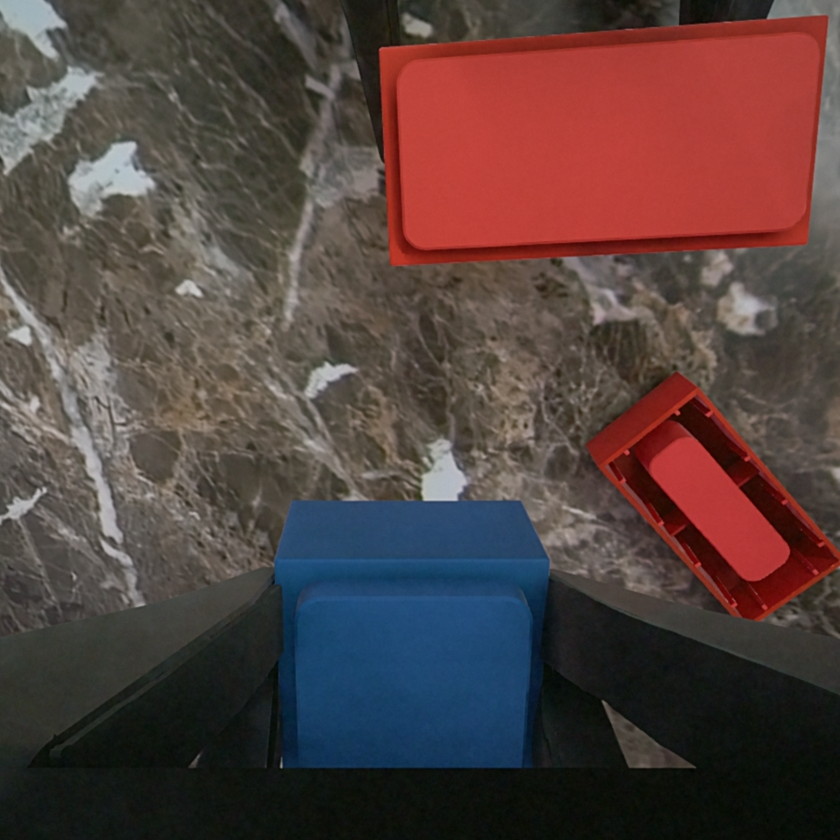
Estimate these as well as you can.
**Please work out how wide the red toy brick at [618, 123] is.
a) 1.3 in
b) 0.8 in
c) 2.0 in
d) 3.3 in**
a

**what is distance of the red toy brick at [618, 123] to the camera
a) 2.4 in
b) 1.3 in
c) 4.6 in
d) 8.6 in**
c

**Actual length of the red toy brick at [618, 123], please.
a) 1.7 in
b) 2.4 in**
b

